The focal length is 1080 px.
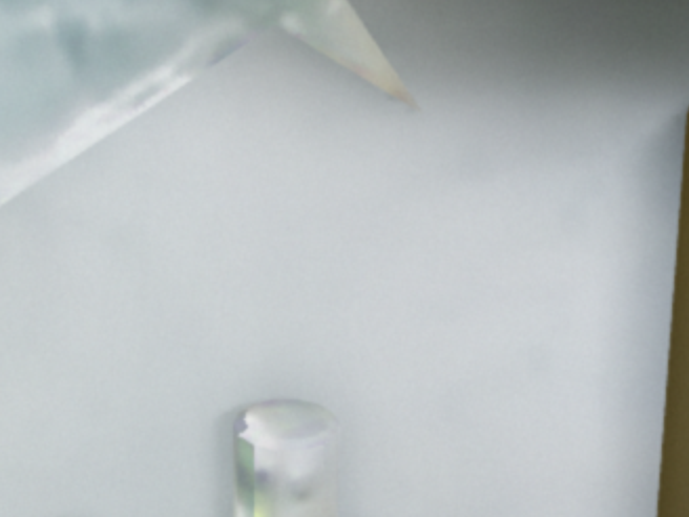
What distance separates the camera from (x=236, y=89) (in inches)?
6.48

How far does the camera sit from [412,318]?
18.0 cm

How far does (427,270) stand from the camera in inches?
7.00

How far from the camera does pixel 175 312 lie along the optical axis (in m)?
0.176

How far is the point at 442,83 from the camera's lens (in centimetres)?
16.7

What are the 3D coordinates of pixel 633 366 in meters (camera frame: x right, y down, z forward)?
(0.047, 0.017, 0.187)

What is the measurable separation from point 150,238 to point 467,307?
0.173ft

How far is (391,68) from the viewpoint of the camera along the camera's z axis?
163mm

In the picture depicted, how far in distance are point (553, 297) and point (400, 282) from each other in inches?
0.99

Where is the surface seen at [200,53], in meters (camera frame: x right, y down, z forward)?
(-0.022, -0.031, 0.160)

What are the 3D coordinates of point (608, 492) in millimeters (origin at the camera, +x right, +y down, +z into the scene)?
(44, 39, 195)

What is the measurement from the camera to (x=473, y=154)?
17.2cm

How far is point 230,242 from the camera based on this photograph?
173 millimetres

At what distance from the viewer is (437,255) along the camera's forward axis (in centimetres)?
17.7
